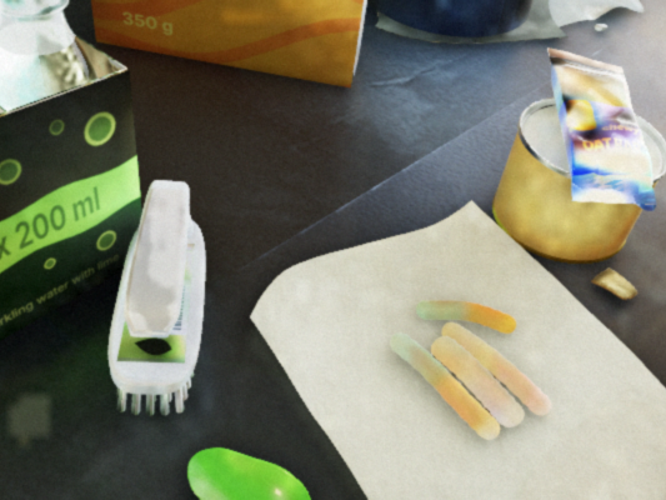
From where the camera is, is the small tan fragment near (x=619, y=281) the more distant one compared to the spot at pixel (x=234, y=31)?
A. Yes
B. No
B
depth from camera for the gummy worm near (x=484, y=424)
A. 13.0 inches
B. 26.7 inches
A
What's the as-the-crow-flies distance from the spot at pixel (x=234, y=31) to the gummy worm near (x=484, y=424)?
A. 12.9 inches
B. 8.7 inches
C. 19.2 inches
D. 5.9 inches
A
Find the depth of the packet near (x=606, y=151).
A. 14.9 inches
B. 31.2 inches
A
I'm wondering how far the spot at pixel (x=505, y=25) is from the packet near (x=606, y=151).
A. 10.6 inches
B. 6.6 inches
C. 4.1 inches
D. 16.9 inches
A
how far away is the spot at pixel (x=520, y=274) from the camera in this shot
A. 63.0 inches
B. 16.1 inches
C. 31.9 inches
B
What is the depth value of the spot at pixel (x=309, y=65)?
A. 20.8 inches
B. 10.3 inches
A
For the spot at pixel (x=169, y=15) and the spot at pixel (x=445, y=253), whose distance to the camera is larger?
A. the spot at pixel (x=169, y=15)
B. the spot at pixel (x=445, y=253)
A
